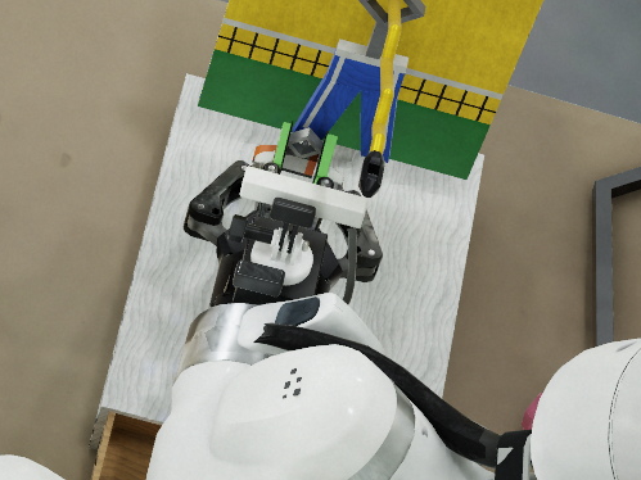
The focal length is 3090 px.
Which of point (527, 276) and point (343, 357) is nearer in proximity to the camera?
point (343, 357)

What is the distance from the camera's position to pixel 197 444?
1900 millimetres

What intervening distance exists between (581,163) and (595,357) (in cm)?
64.4

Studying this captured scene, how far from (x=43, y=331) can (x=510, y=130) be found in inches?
16.52

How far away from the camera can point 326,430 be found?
6.042 ft

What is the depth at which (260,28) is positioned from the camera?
2.119m

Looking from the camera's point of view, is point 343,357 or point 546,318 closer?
point 343,357

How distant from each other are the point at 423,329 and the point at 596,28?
1.556 m

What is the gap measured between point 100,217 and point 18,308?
0.340 feet

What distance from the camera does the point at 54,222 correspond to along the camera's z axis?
2.208 metres

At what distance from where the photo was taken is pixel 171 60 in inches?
91.29

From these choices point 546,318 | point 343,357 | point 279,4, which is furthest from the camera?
point 546,318

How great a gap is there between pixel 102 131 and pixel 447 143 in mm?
265

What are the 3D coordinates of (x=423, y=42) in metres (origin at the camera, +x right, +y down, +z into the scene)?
(0.070, -0.134, 2.103)

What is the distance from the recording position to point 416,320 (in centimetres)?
216.0

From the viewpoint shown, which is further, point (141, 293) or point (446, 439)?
point (141, 293)

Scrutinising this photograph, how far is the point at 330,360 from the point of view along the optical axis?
186.6cm

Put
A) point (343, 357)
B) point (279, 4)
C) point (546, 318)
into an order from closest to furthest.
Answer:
1. point (343, 357)
2. point (279, 4)
3. point (546, 318)

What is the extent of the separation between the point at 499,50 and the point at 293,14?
142 mm

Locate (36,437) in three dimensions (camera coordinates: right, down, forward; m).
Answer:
(-0.193, 0.134, 2.100)

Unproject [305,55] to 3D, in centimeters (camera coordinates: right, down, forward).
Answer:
(-1.1, -12.7, 213.3)

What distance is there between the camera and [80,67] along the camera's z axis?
7.533 ft

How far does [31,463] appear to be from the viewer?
5.898 ft
